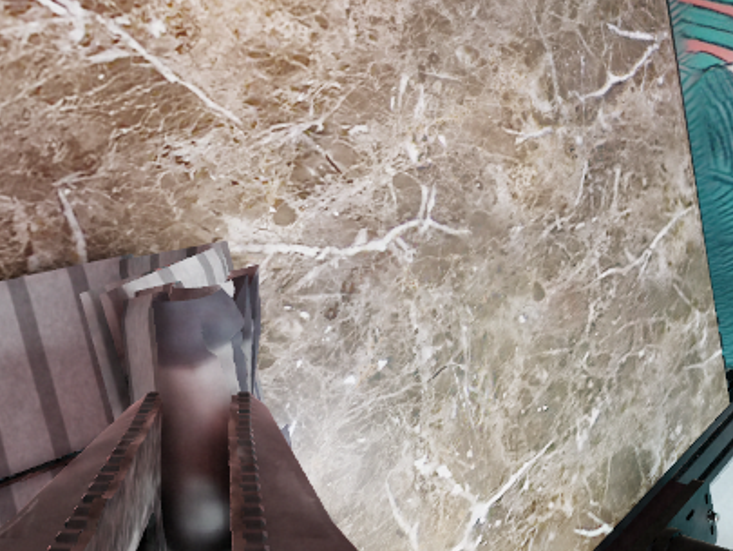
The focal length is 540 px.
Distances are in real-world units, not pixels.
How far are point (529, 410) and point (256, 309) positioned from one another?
1.355 feet

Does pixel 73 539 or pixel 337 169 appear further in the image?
pixel 337 169

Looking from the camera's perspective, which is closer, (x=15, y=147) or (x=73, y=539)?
(x=73, y=539)

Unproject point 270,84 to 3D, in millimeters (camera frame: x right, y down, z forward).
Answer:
(-58, -109, 309)

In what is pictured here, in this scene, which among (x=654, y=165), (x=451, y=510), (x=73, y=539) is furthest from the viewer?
(x=654, y=165)

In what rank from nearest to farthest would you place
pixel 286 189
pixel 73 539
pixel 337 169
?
pixel 73 539 → pixel 286 189 → pixel 337 169

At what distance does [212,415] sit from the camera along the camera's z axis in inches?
2.74

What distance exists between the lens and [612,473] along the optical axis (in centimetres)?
54.3

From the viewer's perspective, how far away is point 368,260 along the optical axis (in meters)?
0.35

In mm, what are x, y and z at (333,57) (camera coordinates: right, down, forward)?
(-24, -133, 341)

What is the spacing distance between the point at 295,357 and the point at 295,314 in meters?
0.03

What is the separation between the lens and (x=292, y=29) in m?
0.32

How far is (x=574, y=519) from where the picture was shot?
502 millimetres

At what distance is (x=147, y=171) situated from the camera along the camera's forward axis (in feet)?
0.84

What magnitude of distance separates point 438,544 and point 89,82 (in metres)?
0.37

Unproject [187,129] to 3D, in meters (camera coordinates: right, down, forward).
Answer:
(-0.095, -0.076, 0.273)

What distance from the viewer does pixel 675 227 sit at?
631mm

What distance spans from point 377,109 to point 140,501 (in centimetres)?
33.5

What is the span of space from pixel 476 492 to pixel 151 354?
35.5 centimetres

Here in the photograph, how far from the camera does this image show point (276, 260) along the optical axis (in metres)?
0.31

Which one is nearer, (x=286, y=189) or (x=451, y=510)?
(x=286, y=189)

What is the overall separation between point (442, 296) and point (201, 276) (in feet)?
0.79

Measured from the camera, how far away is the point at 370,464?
1.147 feet
